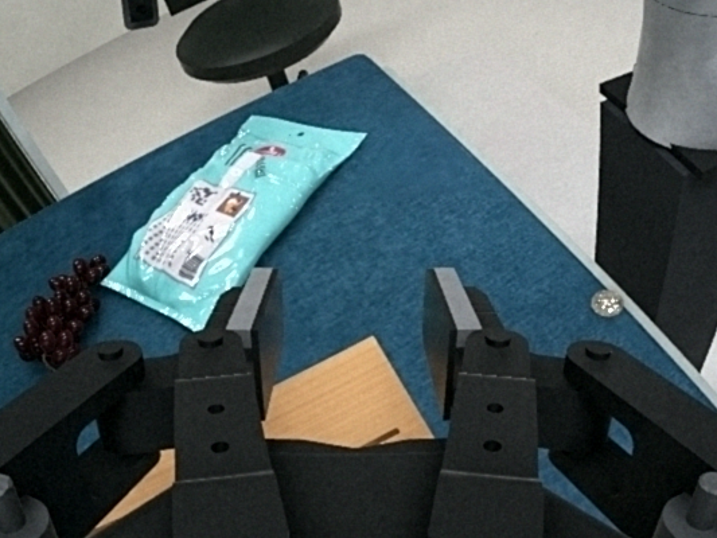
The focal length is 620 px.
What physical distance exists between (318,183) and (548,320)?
274 mm

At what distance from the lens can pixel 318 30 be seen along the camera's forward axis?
4.650 ft

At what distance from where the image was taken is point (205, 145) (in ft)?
2.405

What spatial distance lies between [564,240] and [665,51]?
19.7 cm

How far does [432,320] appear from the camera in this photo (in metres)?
0.145

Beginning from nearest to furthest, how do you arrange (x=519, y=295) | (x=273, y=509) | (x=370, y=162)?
(x=273, y=509) < (x=519, y=295) < (x=370, y=162)

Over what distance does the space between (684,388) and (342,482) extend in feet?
1.297

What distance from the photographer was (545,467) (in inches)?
15.29

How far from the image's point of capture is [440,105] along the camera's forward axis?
1.923m

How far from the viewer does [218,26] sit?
149.5 cm

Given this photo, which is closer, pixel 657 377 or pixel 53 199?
pixel 657 377

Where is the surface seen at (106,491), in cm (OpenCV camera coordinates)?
(-4.5, 4.0, 10.0)

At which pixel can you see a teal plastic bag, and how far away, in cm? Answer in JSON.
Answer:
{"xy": [207, 207], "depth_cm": 59.9}

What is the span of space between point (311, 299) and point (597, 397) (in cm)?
44.1

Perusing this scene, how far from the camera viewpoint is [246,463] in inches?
2.90

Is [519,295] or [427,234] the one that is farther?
[427,234]

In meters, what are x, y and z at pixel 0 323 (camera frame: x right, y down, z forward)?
(-0.403, 0.065, 0.619)

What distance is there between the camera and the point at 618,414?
96mm
